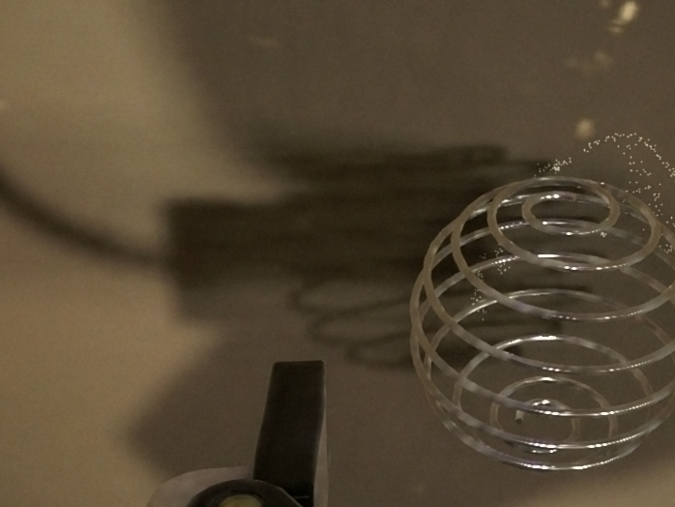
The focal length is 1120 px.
How much farther into the scene does the surface at (x=125, y=403) lie than the surface at (x=547, y=106)? In inches, please. No need to be exact. Say it as you would aloud.
Answer:
two inches
Give me the range from the camera to the surface at (x=156, y=397). In inches, please. No need to be exact. Say it as you would aloud.
Answer:
ten inches
Checking: how far is the surface at (x=149, y=23) from my camera right now? In inches, please. No need to be exact. Say it as you would aloud.
Answer:
eight inches
Has the surface at (x=361, y=402) got more than 5 inches of space between it and the camera? (yes/no)
Answer:
yes
Measure the surface at (x=149, y=23) to the surface at (x=156, y=397), straight line. In inches, please. No need to be exact. Say it as you would aloud.
Answer:
four inches
Estimate the distance between the camera and the surface at (x=24, y=191). In inches, please. No need to be exact. Say it as you would aloud.
Answer:
nine inches
I'm wondering how far the surface at (x=361, y=402) is from the surface at (x=125, y=403). In inches, please. No need to be exact. Say it as you would aloud.
Answer:
two inches
